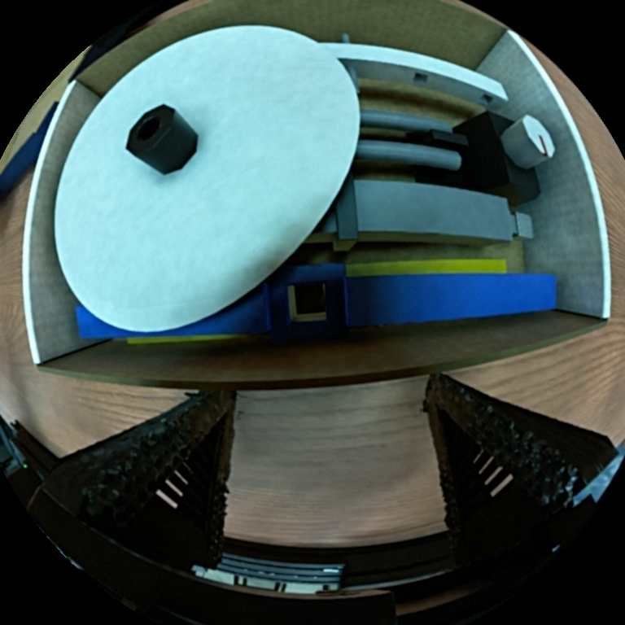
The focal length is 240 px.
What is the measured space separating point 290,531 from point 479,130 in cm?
28.3

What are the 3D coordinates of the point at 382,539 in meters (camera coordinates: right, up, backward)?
(0.059, -0.192, -0.131)

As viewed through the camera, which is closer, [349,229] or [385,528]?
[349,229]

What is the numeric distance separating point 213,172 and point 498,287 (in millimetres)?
111

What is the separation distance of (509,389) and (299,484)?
0.484 ft

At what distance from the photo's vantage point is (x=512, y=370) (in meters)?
0.11

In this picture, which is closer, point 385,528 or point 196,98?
point 196,98

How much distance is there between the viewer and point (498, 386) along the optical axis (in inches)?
4.40

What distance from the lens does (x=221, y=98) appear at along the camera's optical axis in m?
0.06

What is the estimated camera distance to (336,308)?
0.267 ft

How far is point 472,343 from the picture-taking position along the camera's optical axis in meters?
0.06

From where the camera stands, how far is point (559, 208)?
64 mm

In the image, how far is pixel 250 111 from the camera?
6.2 centimetres

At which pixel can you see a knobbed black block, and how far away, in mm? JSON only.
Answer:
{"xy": [484, 142], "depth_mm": 73}

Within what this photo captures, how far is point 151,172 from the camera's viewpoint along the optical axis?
0.233 feet

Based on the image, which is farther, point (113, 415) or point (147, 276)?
point (113, 415)

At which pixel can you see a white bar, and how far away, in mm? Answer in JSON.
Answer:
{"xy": [398, 63], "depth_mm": 60}

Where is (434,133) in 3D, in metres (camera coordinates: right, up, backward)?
(0.052, 0.077, -0.073)

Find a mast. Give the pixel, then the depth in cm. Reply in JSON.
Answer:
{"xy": [352, 205], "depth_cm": 7.4}

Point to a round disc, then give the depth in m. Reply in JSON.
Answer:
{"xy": [229, 172], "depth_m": 0.065}

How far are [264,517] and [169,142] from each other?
22.1cm
